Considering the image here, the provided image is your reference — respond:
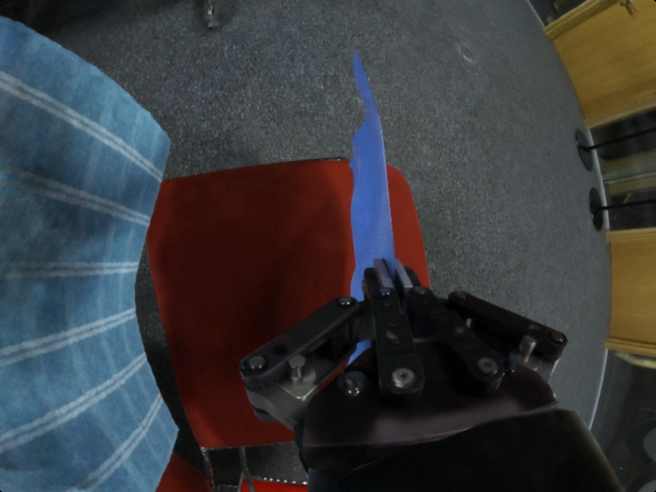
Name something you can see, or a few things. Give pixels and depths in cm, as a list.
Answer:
- blue cloth [377,220]: 21.7 cm

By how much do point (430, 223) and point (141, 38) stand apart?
1.336 metres

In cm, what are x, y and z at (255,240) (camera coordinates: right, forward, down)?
(-10.1, 38.7, -0.8)

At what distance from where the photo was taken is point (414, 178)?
38.38 inches

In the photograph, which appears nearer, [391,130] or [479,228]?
[391,130]

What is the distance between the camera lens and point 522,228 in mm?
1151

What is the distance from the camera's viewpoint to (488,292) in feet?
3.480

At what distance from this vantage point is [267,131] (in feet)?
2.734

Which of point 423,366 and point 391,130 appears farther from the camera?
point 391,130

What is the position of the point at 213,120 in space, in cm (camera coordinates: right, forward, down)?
(-36.6, 78.5, -40.1)

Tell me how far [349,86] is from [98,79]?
3.064ft

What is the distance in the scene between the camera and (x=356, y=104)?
3.036ft

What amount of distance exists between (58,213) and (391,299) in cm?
22.4

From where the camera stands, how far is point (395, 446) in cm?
5.6

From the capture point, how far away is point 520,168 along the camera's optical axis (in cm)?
117.7

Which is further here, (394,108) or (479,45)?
(479,45)

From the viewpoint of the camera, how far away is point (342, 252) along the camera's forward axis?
1.320 ft

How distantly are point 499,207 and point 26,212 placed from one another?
1.399 metres
